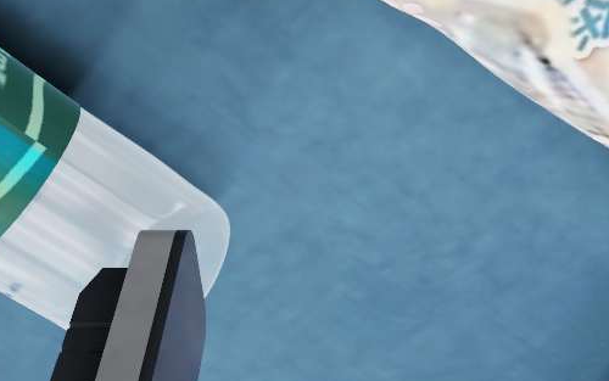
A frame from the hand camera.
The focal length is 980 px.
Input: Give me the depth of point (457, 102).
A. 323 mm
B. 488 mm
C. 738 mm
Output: A
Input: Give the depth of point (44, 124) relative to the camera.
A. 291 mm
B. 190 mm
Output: A
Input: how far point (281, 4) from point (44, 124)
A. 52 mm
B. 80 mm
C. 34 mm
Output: B
